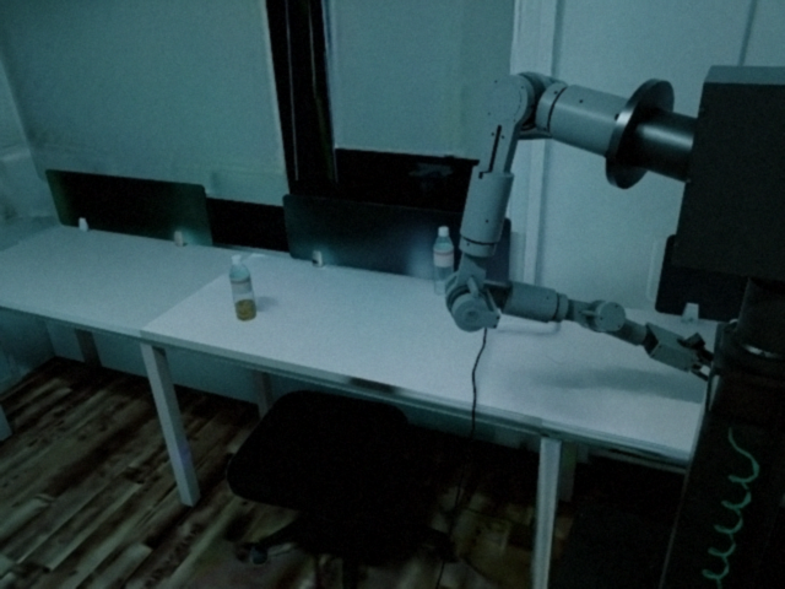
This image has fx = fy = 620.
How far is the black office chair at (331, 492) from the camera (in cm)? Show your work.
Actual size ≈ 56.0 cm
Edges: (298, 390), (353, 559)
Size in pixels = √((353 − 298)² + (559 − 390)²) = 178 px
Depth = focal length × actual size ÷ size in pixels = 620 × 56.0 ÷ 178 = 195.1 cm
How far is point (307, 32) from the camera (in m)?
2.09
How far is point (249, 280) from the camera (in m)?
1.82
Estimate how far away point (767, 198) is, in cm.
81.5
